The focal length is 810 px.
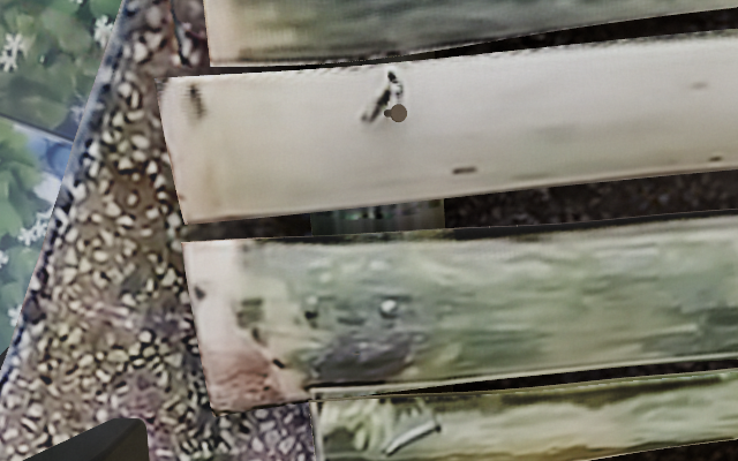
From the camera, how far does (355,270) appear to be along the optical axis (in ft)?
0.642

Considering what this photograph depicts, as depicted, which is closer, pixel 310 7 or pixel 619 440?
pixel 310 7

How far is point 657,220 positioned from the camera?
0.205 meters

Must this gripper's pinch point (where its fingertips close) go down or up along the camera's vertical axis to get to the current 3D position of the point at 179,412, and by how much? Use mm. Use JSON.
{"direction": "down", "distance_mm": 20}

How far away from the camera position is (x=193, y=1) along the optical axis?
0.694 ft

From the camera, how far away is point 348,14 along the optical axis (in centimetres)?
18.8

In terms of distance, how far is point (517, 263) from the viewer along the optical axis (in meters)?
0.200

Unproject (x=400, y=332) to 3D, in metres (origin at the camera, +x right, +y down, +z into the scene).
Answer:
(0.008, 0.025, 0.199)

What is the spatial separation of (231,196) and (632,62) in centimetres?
10.0

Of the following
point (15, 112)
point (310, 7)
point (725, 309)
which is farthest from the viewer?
point (15, 112)

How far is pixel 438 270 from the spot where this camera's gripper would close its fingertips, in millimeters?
93

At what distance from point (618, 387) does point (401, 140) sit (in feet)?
0.281

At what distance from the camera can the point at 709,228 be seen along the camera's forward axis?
206 mm

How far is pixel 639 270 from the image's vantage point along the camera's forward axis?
0.668 ft

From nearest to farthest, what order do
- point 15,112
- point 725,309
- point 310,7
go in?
point 310,7 → point 725,309 → point 15,112

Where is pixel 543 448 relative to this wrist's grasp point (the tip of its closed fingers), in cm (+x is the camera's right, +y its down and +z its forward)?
(3.1, 2.6, 10.0)

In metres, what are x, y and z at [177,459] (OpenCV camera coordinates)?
(-0.054, 0.064, 0.226)

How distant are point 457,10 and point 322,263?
0.223 feet

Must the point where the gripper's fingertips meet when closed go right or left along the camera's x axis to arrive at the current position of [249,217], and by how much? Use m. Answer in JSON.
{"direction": "left", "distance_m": 0.043}

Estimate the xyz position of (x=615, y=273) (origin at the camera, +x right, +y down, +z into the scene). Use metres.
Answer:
(0.062, 0.011, 0.203)

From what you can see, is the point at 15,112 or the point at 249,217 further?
the point at 15,112

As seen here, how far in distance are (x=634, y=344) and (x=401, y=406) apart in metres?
0.062

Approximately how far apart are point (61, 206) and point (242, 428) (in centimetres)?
7.8

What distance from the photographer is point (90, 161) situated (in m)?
0.212

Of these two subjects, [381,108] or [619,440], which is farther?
[619,440]

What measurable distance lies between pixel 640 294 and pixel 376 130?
7.9cm

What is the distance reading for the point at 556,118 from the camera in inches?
7.57
